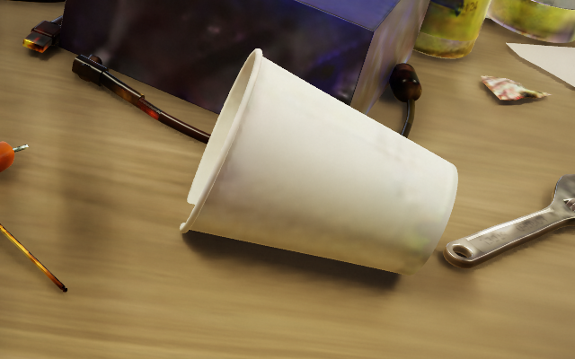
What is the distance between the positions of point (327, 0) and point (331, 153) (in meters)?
0.13

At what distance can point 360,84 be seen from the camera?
642 mm

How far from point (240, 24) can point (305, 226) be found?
0.486ft

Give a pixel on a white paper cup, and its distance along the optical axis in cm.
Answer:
(293, 199), 52.7 cm

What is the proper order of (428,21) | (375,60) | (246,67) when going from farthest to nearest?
1. (428,21)
2. (375,60)
3. (246,67)

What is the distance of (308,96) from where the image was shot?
1.752 ft

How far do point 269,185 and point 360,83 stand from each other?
137mm

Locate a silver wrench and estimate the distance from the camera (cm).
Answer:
[491, 245], 61.2 cm

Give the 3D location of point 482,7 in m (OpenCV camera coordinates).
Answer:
(0.133, -0.117, 0.809)

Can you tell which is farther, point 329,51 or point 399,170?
point 329,51

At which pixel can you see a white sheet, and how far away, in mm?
[562, 66], 859 mm

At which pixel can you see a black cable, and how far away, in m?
(92,69), 0.648 m

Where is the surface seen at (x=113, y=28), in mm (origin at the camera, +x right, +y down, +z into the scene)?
(-97, -84, 661)

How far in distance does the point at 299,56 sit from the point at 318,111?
0.11m

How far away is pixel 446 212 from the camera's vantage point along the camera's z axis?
54.1 centimetres

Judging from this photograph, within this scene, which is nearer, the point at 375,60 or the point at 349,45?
the point at 349,45

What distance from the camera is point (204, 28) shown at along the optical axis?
25.29 inches

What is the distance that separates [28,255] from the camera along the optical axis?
1.657 feet

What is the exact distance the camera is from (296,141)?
1.709 ft

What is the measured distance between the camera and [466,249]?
60.4 cm

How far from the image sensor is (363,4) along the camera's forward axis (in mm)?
639
